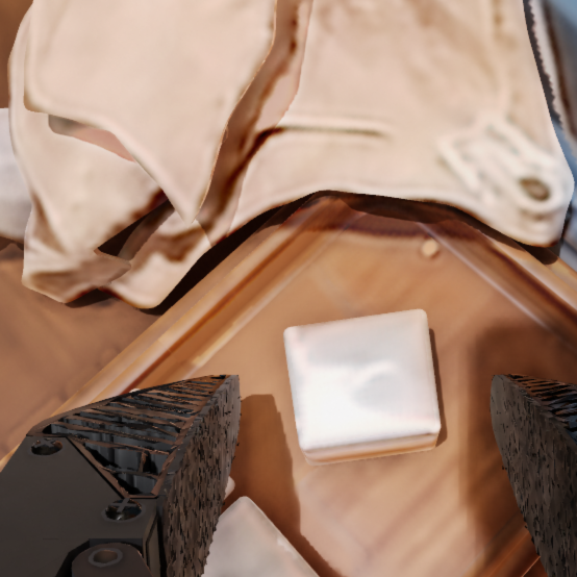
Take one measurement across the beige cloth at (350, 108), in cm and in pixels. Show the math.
Actual span ≈ 13.0 cm
Opposite edges: (8, 108), (547, 108)
Span in the image = 547 − 8 = 539 px
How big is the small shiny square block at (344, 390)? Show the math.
Actual span ≈ 3.1 cm
Opposite edges: (292, 397), (434, 378)
Span in the image = √((434 − 292)² + (397 − 378)²) = 143 px
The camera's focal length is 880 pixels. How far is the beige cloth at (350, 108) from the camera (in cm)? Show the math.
Depth = focal length × actual span / span in the image = 880 × 13.0 / 539 = 21.2 cm
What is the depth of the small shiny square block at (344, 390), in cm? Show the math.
Depth = focal length × actual span / span in the image = 880 × 3.1 / 143 = 19.1 cm
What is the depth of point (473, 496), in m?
0.200
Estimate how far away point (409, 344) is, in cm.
19.2
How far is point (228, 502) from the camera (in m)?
0.203
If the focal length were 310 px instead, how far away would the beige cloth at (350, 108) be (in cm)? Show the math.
Depth = focal length × actual span / span in the image = 310 × 13.0 / 539 = 7.5 cm
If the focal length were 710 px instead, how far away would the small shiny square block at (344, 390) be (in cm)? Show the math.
Depth = focal length × actual span / span in the image = 710 × 3.1 / 143 = 15.4 cm
